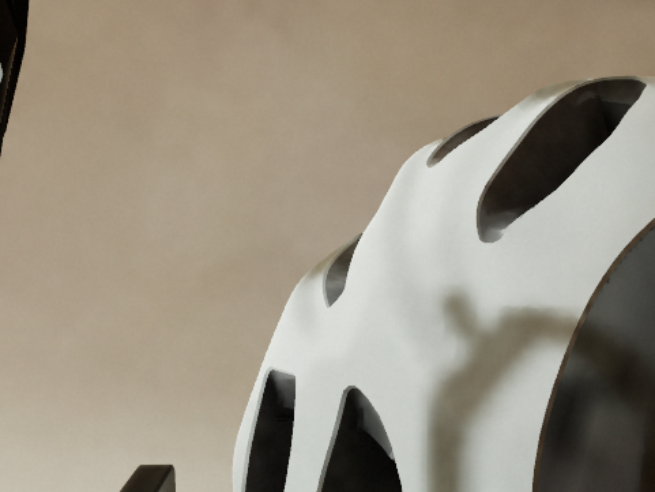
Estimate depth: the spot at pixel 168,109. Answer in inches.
roughly 28.8 inches

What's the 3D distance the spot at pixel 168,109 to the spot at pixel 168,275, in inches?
roughly 6.8 inches

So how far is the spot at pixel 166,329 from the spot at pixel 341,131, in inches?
roughly 10.4 inches

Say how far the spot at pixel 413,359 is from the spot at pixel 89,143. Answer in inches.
roughly 26.8 inches

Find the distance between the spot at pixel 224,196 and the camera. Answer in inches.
roughly 28.2 inches

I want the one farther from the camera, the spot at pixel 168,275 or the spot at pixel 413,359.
the spot at pixel 168,275

